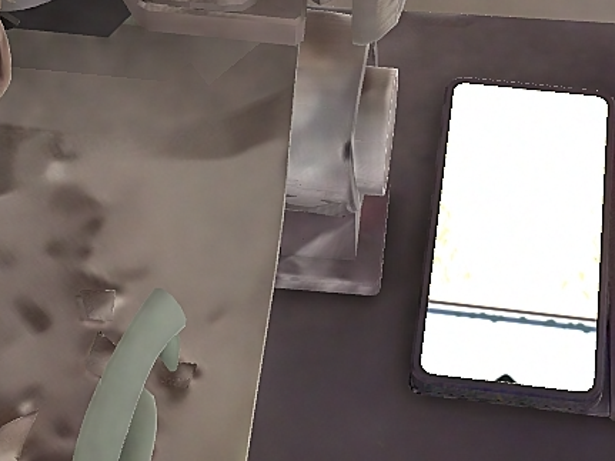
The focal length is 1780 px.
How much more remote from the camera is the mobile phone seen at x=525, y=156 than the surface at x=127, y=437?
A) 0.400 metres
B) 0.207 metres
A)
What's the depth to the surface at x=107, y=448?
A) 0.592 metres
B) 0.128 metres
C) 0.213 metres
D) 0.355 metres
D)
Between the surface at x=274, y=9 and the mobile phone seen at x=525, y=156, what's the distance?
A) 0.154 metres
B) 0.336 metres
B)
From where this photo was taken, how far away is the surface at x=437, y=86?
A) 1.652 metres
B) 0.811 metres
B)
